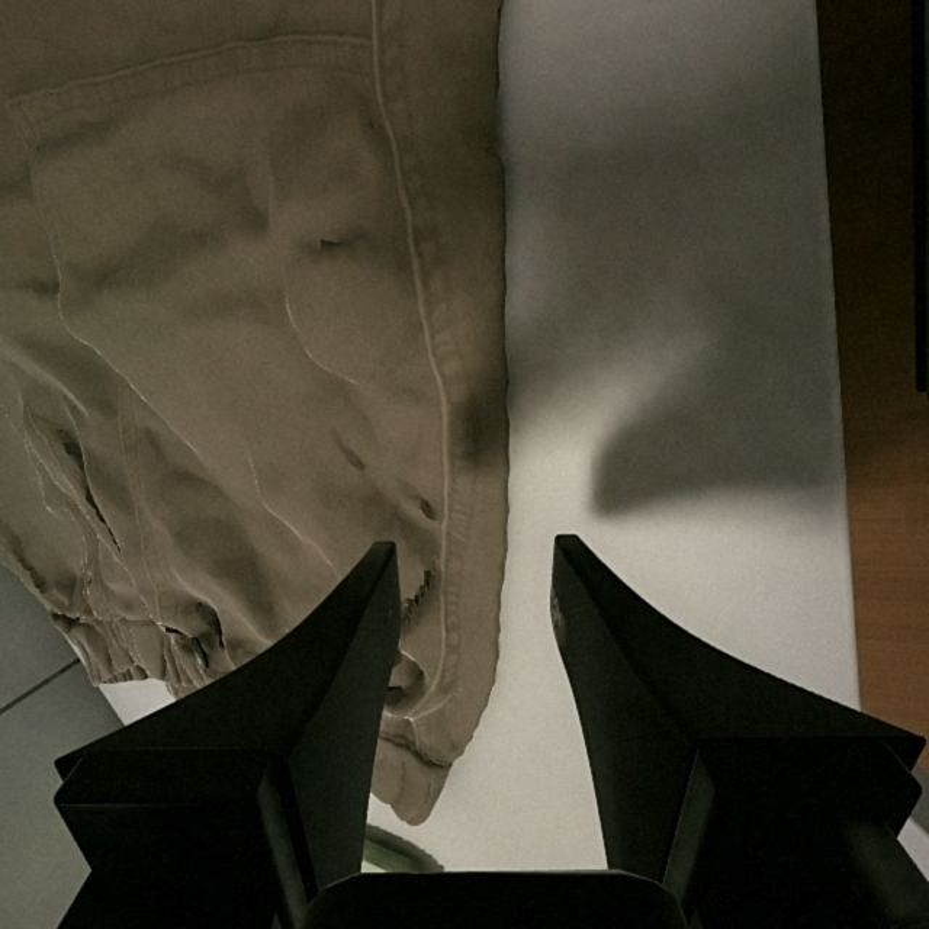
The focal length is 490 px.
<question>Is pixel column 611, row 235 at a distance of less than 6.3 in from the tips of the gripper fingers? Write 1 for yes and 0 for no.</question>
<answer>1</answer>
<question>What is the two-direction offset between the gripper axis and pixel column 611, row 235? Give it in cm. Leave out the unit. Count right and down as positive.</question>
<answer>+2.9, -7.3</answer>
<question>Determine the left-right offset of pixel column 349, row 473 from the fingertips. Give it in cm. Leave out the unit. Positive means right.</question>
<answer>-4.1</answer>
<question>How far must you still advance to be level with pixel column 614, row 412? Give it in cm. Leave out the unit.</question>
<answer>1.5</answer>
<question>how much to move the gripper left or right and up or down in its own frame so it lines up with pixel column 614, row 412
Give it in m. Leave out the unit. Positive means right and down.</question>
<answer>+0.034, -0.034</answer>
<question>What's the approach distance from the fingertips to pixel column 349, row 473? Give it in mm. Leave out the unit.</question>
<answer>48</answer>
